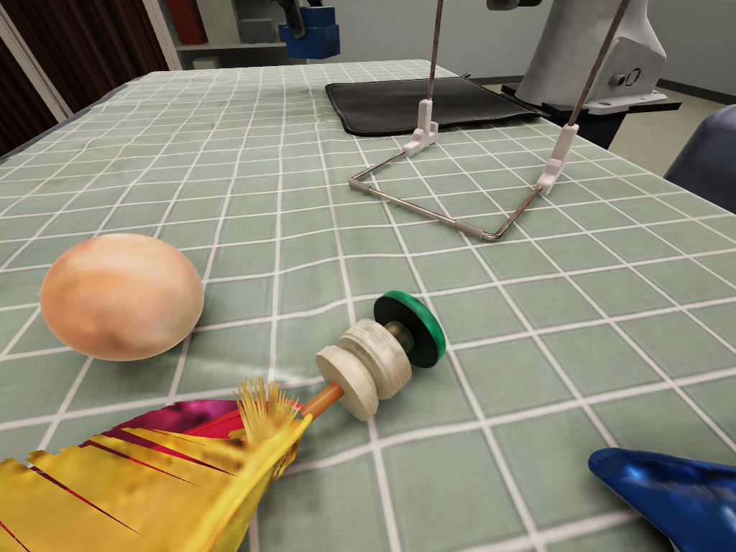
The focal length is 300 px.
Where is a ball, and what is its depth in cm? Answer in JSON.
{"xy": [100, 302], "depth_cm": 12.1}
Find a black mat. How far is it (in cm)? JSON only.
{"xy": [366, 106], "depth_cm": 47.0}
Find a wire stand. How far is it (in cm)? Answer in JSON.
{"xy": [566, 134], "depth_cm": 26.2}
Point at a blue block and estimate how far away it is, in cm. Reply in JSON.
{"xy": [326, 37], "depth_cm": 46.4}
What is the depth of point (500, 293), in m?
0.19
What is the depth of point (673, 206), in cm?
25.9
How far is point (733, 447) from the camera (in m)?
0.12
